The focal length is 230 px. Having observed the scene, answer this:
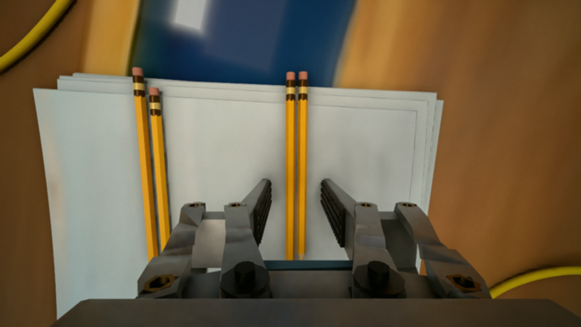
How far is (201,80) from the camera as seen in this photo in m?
0.181

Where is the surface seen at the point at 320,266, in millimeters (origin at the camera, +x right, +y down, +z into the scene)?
(8, 28, 63)

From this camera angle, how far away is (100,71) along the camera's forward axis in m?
0.179

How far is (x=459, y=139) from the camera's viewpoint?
0.192m

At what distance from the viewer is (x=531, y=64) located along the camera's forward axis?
0.608 feet

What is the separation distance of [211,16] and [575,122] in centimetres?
31.2

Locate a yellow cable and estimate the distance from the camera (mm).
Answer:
[535, 275], 202 mm

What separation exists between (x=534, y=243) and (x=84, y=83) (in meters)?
0.402

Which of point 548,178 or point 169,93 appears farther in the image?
point 548,178

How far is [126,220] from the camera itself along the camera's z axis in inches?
7.39

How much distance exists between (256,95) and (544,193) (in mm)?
264

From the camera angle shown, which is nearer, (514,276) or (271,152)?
(271,152)

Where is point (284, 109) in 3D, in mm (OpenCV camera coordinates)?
(-5, -42, 178)

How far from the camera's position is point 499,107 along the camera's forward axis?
18.9 centimetres

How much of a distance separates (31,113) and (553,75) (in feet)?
1.389

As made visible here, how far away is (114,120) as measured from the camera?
0.579ft

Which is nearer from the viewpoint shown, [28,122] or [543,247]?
[28,122]

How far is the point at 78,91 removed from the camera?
0.174 m

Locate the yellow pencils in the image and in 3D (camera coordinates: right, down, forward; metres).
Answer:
(141, 108), at (-0.110, -0.041, 0.169)
